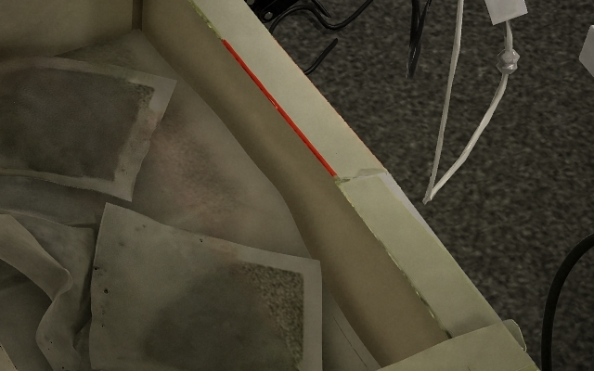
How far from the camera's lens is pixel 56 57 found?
0.649 metres

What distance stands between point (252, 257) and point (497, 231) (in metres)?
1.357

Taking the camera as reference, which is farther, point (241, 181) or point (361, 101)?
point (361, 101)

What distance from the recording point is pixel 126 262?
0.584 metres

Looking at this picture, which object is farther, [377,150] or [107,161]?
[377,150]

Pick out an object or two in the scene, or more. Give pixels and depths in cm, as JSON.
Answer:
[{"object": "tea bag", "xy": [114, 121], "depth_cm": 62.6}]

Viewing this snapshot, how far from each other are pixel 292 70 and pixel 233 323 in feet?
0.272

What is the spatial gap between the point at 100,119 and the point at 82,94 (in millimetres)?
14

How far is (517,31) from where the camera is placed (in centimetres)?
216.8

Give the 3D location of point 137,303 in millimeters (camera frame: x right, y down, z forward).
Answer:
(-50, 37, 575)

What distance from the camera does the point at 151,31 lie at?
690 mm

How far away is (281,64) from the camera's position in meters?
0.585

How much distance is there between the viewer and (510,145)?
2033 millimetres

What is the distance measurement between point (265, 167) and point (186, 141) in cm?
3.0

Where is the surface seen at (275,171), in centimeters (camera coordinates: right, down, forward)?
(-0.8, -0.5, 63.6)

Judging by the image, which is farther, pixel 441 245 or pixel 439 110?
pixel 439 110

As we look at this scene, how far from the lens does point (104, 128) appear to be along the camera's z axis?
2.044 ft

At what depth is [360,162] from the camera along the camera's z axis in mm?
556
